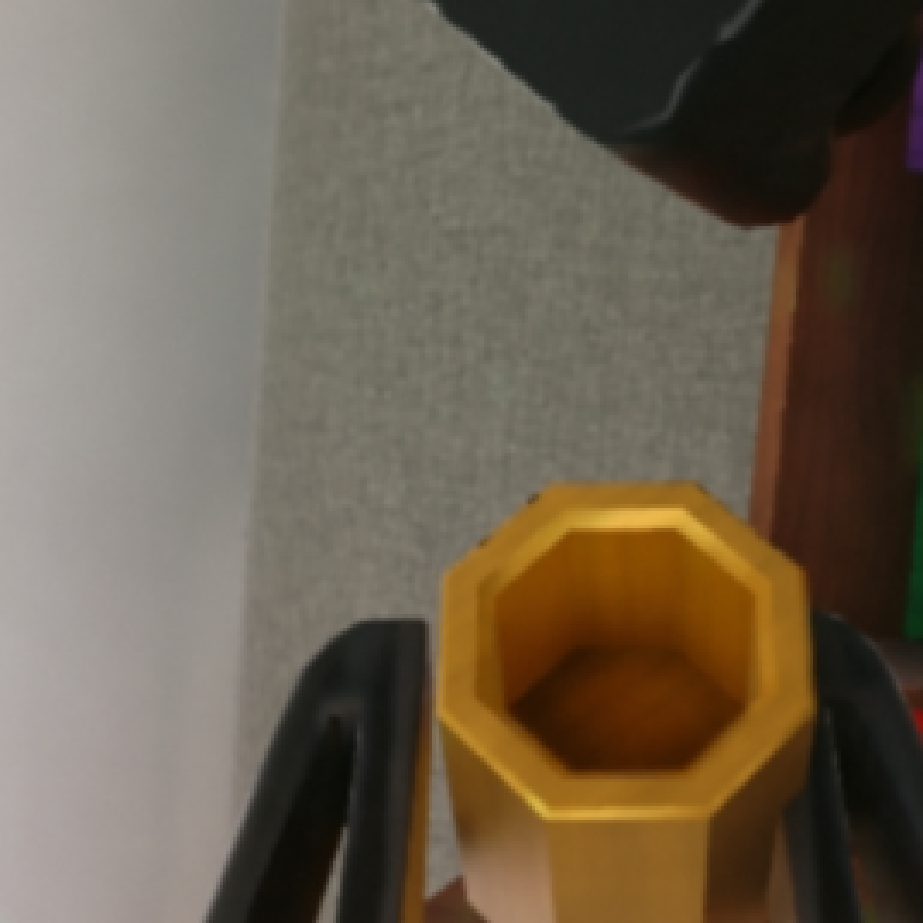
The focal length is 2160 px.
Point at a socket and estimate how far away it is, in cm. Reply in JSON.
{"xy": [633, 735], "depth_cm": 9.6}
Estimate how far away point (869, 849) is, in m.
0.096
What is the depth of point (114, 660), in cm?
78.6
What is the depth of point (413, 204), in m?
0.574
